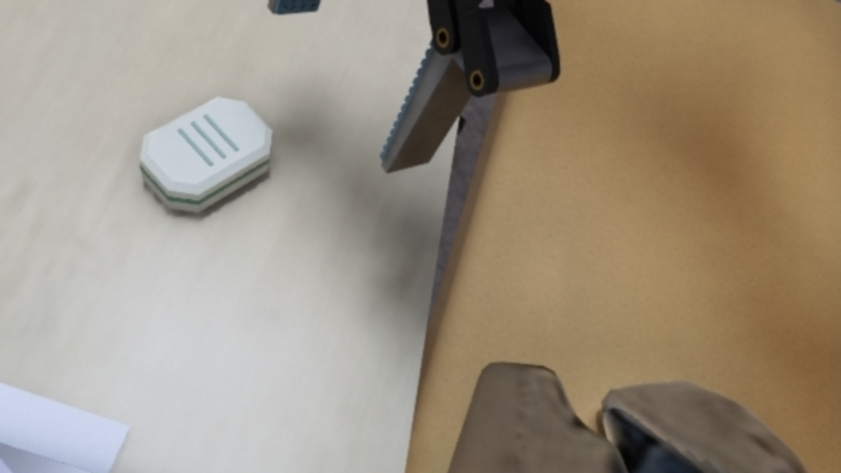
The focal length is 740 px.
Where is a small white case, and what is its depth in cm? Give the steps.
Location: (172, 165)
Opposite edges: (149, 187), (261, 119)
Span in the image = √((261 - 149)² + (187 - 119)²) = 131 px
Real span ≈ 6.7 cm
Depth = focal length · real span / span in the image = 740 · 6.7 / 131 = 37.8 cm
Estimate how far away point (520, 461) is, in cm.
60.4
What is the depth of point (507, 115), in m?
0.892
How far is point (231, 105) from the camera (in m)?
0.383
